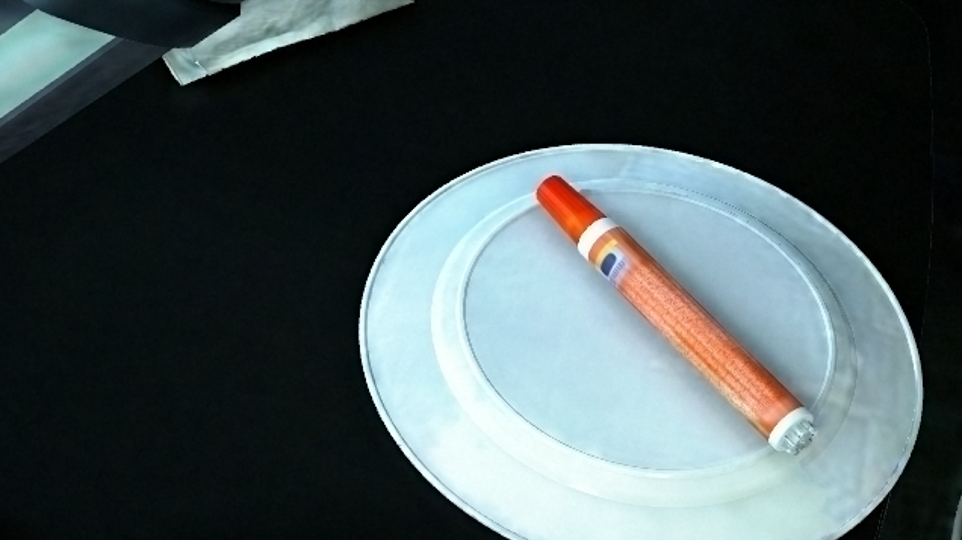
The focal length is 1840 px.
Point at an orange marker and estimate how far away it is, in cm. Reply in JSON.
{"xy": [652, 280], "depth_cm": 60.4}
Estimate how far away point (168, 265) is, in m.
0.624
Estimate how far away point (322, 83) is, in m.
0.692
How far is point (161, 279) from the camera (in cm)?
62.0
